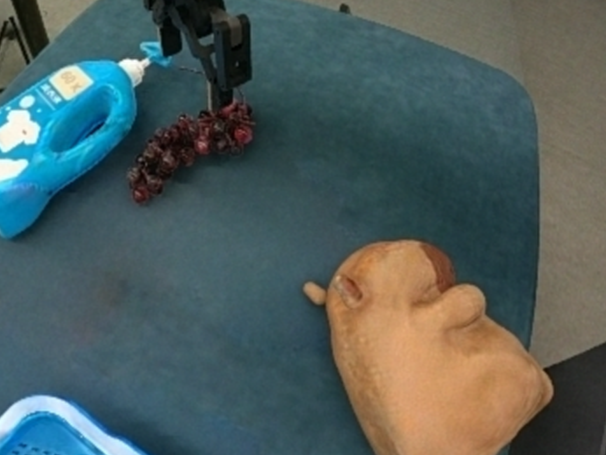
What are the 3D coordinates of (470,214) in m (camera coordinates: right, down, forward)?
(0.193, -0.011, 0.478)

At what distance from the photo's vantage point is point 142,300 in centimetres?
37.3

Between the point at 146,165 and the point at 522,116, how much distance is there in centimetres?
52.5

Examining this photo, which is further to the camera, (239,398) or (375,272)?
(239,398)

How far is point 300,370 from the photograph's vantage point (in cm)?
36.9

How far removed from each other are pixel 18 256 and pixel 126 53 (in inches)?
12.50

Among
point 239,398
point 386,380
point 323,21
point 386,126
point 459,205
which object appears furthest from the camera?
point 323,21

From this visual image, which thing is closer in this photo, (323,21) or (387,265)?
(387,265)

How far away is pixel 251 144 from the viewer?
476 mm

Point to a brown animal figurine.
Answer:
(465, 387)

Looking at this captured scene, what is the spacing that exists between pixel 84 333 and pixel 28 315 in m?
0.060

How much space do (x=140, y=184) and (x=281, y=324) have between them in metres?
0.194

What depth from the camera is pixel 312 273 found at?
0.414 m

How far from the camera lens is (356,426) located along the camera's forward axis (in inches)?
13.88

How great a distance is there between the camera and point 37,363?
324 millimetres

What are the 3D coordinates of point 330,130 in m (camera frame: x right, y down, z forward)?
(0.033, -0.113, 0.504)

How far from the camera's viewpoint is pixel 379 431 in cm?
28.4

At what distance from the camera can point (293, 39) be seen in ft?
1.902

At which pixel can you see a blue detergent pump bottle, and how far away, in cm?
(18, 142), 34.6 cm
